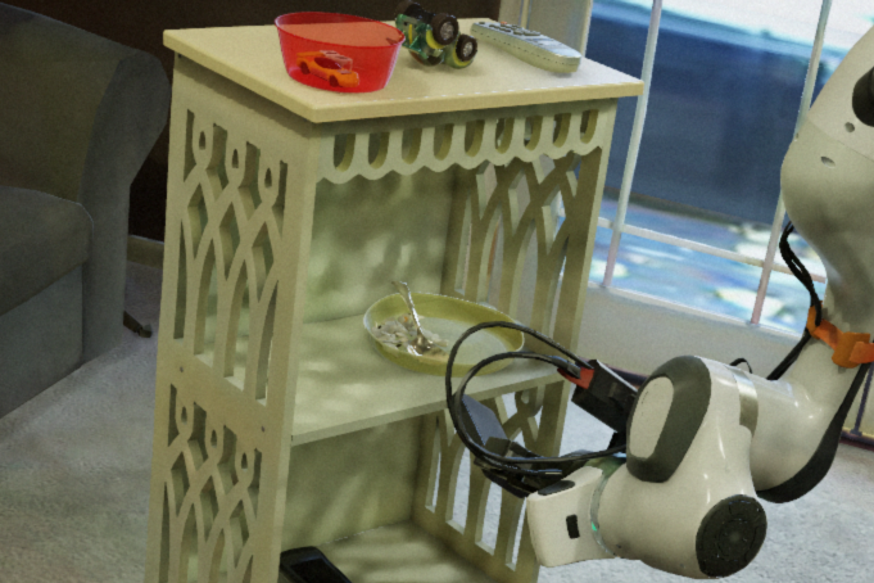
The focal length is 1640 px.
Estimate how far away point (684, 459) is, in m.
1.316
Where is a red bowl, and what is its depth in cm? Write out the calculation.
Location: (349, 67)
Edges: (279, 44), (396, 61)
Apparent size = √((396 - 279)² + (61 - 44)²) = 118 px
Physical size ≈ 10.6 cm
Distance = focal length · physical size / apparent size = 1640 · 10.6 / 118 = 147.3 cm
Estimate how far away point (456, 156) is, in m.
1.612
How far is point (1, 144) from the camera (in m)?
3.205
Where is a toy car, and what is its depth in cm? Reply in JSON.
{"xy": [431, 34], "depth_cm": 158.5}
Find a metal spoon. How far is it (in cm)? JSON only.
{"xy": [419, 344], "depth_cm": 183.4}
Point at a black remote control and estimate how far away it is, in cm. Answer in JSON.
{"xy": [298, 564], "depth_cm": 193.6}
